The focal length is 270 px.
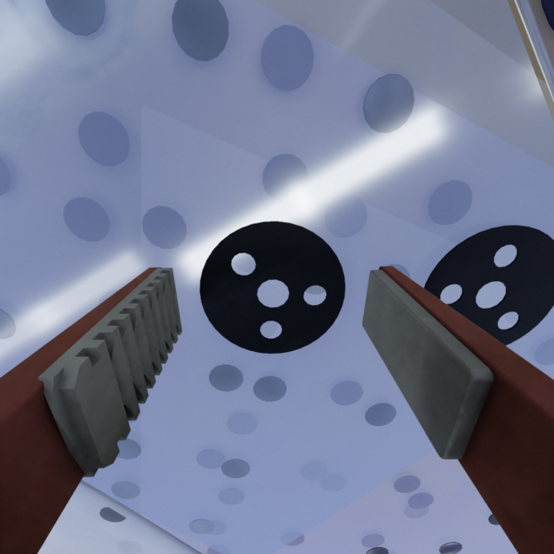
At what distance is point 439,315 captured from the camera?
0.164 ft

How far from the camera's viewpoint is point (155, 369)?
62mm

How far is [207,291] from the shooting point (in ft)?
0.279

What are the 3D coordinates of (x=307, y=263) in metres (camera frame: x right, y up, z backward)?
(0.009, 0.004, -0.083)

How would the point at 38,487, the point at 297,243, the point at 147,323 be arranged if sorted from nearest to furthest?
the point at 38,487, the point at 147,323, the point at 297,243

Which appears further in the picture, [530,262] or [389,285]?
[530,262]

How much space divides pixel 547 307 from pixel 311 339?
81 mm

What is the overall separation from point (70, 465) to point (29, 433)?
0.42 inches

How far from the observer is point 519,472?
33 mm

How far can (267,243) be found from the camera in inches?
3.14

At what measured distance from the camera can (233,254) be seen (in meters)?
0.081

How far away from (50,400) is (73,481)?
1.5cm

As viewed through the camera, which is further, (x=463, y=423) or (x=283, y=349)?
(x=283, y=349)

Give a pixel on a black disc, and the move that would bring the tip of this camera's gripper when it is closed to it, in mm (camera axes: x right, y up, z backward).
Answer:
[294,305], offset (7, -3, -11)

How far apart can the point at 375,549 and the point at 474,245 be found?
179mm

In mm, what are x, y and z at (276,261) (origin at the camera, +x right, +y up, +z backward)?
(0, 5, -82)

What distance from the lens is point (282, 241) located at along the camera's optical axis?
8.0 cm

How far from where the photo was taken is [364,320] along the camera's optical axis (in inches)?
3.09
